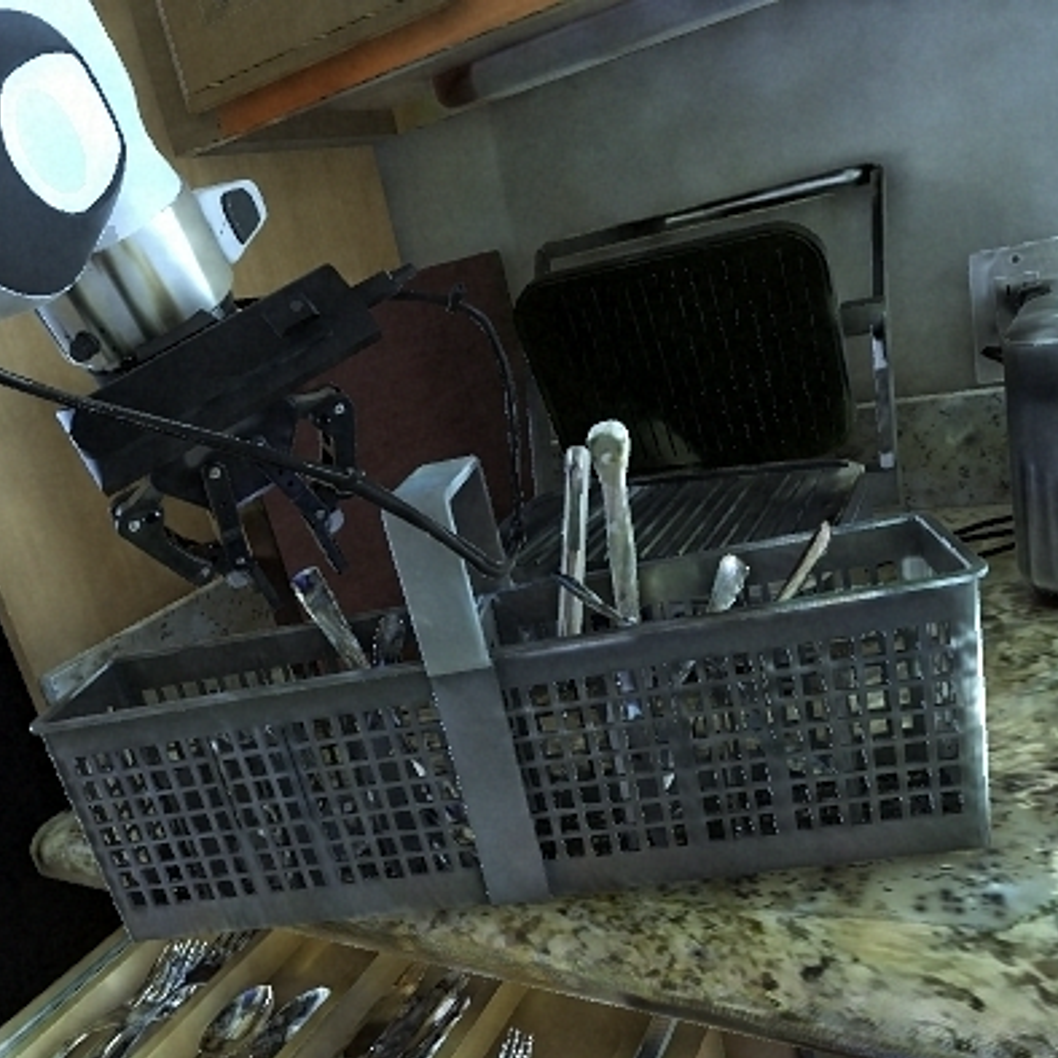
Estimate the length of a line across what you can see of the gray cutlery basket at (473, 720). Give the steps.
Physical size ≈ 46.8 cm
Opposite edges: (46, 748), (982, 653)
Size in pixels = √((982 - 46)² + (748 - 653)²) = 941 px
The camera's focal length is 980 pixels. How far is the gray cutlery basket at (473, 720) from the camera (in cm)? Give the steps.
Depth = focal length × physical size / size in pixels = 980 × 46.8 / 941 = 48.7 cm
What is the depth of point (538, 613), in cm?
55.5
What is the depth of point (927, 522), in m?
0.492
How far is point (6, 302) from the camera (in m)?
0.327
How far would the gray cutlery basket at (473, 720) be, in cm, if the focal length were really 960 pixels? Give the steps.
Depth = focal length × physical size / size in pixels = 960 × 46.8 / 941 = 47.7 cm
